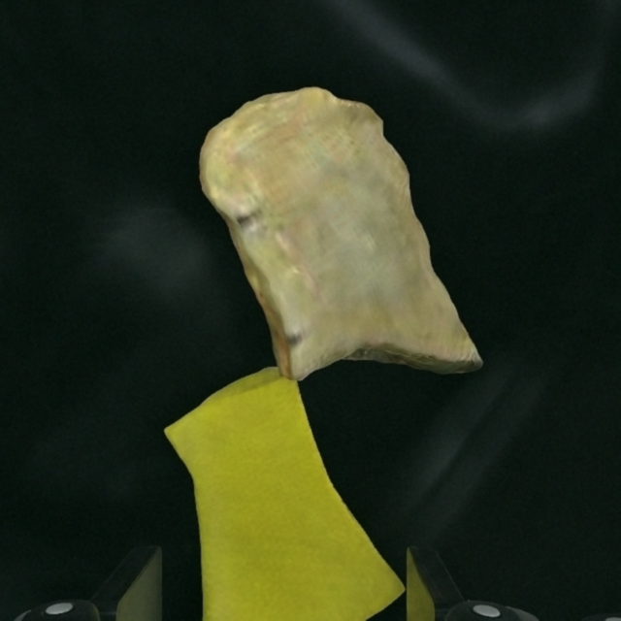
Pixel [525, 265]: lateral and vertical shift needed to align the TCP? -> Needs 6.4 centimeters right and 7.6 centimeters up to point at pixel [525, 265].
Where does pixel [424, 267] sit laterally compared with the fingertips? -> 3.4 centimeters right, more or less.
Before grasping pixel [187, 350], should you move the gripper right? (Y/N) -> N
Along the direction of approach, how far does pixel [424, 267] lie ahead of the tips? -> I'd say 1.3 centimeters.
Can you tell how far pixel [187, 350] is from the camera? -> Close to 17.0 centimeters.
